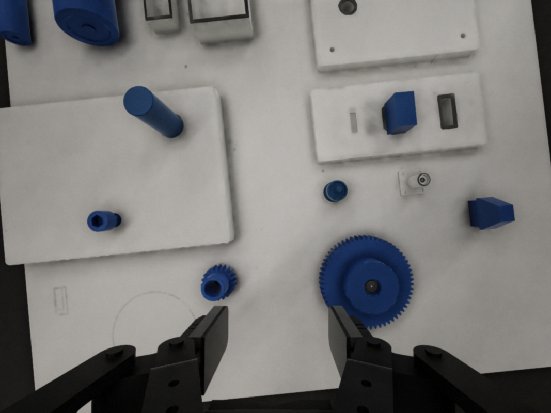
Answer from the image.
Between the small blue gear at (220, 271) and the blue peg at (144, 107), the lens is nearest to the blue peg.
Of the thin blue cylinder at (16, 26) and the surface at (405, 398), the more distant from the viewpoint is the thin blue cylinder at (16, 26).
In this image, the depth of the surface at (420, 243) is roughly 169 mm.
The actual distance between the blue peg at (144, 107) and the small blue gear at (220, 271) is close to 106 mm.
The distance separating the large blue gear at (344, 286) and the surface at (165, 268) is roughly 126 mm.
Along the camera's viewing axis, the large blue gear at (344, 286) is 157 mm out.
